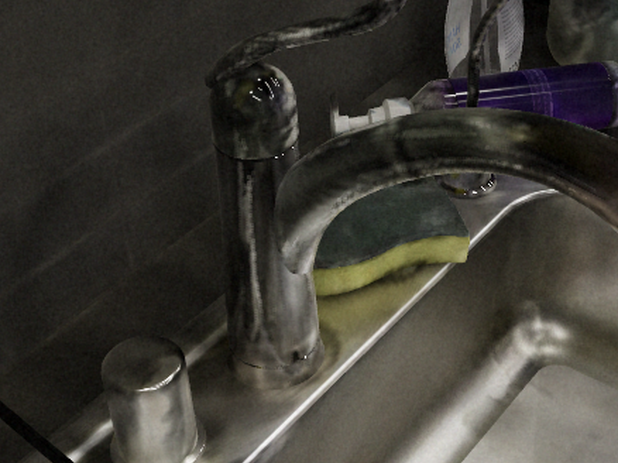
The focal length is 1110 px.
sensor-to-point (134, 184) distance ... 67.1 cm
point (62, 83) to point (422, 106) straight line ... 25.9 cm
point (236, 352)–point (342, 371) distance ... 6.0 cm
